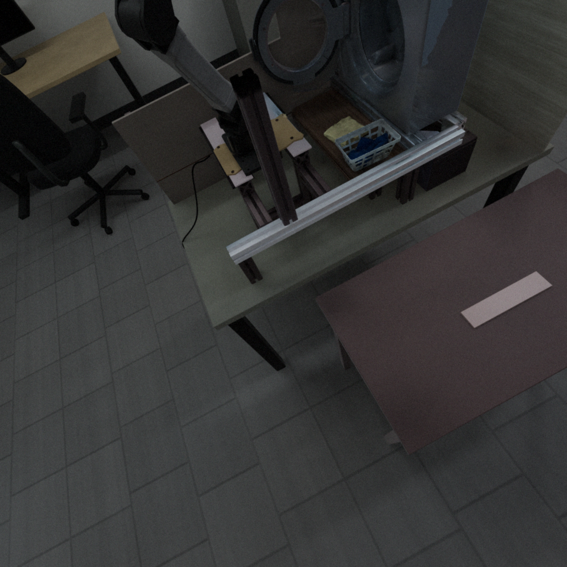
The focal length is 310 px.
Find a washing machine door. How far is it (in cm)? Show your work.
Pixel: (293, 30)
Opposite edges: (249, 42), (338, 42)
Size in pixels = 338 - 249 = 89 px
True size ≈ 25.4 cm
Depth = focal length * true size / size in pixels = 310 * 25.4 / 89 = 88.5 cm
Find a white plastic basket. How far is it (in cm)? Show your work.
Pixel: (381, 122)
Opposite edges: (343, 156), (396, 132)
Size in pixels = sqrt((396 - 343)^2 + (156 - 132)^2) = 58 px
True size ≈ 15.4 cm
Depth = focal length * true size / size in pixels = 310 * 15.4 / 58 = 82.3 cm
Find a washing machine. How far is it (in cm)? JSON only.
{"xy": [421, 80], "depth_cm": 72.4}
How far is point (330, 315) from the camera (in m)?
0.835
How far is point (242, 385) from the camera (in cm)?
155.1
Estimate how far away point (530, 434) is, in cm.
121.3
